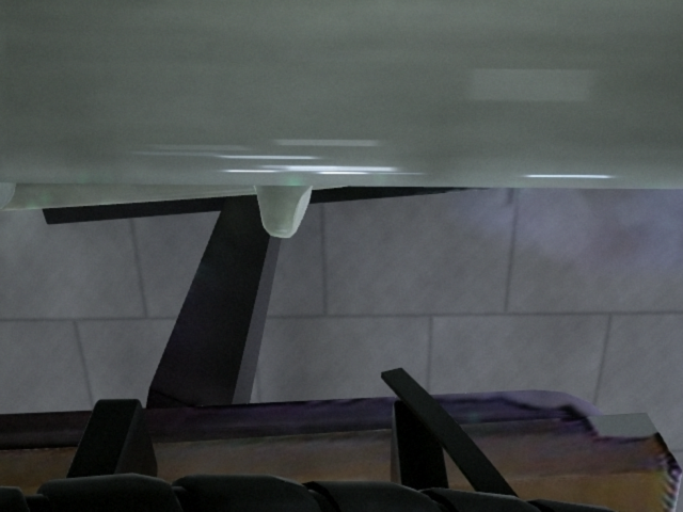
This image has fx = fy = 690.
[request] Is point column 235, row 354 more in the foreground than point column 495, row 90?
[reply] no
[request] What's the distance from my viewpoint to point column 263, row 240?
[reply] 725 millimeters
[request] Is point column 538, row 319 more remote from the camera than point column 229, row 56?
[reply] yes
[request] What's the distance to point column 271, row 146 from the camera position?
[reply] 102 millimeters
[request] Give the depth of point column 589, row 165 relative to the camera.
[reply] 104 millimeters
